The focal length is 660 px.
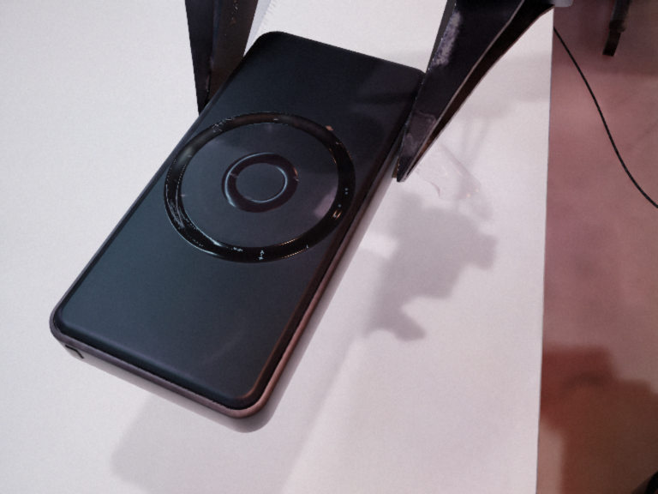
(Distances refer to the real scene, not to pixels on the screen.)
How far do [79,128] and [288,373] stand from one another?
28.5 centimetres

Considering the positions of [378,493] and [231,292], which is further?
[378,493]

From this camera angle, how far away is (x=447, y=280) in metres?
0.33

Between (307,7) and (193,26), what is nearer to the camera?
(193,26)

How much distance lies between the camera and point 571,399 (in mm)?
1072

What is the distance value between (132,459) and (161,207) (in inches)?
5.36

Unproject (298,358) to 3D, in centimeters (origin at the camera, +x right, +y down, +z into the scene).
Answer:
(-0.9, 3.2, 18.9)

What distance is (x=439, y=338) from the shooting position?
31.5 centimetres

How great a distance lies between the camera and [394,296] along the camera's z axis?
1.079 ft

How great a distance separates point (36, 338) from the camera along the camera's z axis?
32.3cm

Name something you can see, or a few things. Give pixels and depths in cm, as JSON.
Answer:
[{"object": "black power bank", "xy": [190, 273], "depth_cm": 19.3}]

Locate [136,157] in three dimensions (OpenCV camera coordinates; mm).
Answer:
(-114, -53, 390)

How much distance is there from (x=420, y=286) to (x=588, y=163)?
115.6 centimetres

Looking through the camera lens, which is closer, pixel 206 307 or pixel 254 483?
pixel 206 307

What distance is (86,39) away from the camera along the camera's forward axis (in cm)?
45.6

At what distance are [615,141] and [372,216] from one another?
1332 mm

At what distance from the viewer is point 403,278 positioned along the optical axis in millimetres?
335

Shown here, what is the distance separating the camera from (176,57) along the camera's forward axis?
0.44 m
